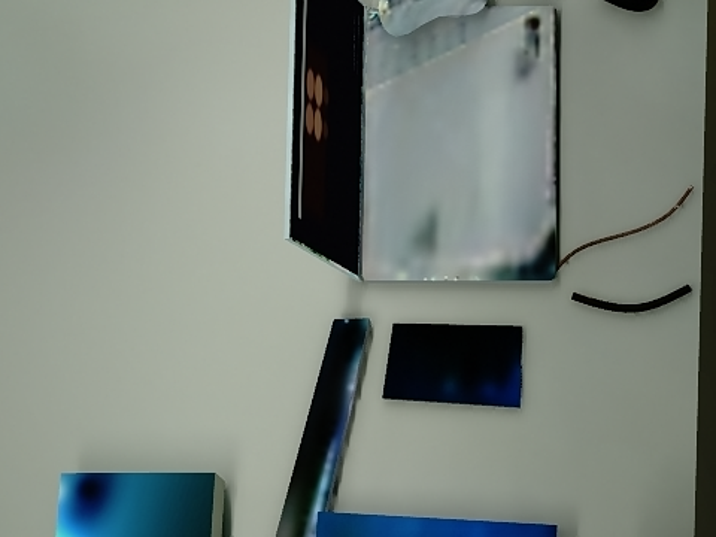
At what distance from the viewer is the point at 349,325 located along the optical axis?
291.5cm

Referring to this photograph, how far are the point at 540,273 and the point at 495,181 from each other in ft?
0.421

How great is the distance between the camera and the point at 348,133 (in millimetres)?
2915

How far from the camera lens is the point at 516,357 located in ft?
9.534

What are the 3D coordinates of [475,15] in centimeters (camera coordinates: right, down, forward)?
(14.6, -31.5, 299.1)

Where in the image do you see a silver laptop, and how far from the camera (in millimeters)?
(375,166), 2964 millimeters

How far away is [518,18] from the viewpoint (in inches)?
117.52

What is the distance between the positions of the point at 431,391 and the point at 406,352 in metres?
0.057

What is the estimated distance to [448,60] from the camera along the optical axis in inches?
117.44

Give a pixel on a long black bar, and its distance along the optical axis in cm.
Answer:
(318, 452), 288.8 cm

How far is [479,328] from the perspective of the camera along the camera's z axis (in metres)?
2.917

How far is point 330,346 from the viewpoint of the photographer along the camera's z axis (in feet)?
9.556

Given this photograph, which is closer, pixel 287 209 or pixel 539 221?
pixel 287 209

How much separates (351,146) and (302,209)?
197mm

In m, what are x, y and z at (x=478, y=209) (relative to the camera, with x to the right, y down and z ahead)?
(0.147, -0.072, 2.940)

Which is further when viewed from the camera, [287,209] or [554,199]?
[554,199]

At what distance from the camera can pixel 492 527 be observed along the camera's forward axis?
280.9 cm

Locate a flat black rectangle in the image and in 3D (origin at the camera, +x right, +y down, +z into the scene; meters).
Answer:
(449, 352), at (0.111, 0.102, 2.915)

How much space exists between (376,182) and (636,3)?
0.389 m
